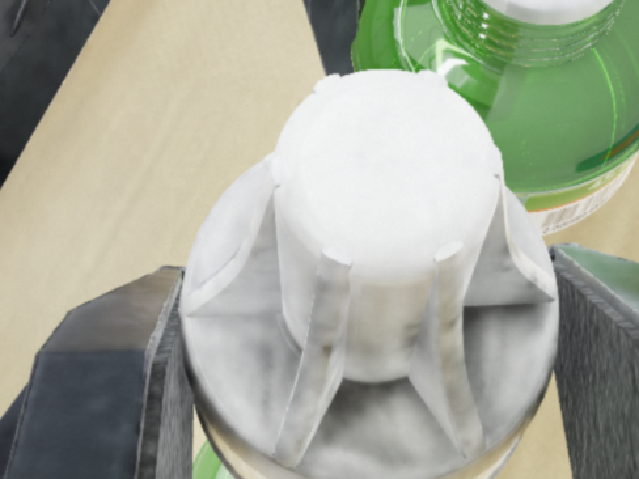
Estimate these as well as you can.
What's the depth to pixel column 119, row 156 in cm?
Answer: ~29.4 cm.
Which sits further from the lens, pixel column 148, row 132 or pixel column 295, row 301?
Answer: Pixel column 148, row 132.
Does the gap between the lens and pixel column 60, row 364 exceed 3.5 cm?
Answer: Yes.
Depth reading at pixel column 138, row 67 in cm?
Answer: ~30.1 cm.
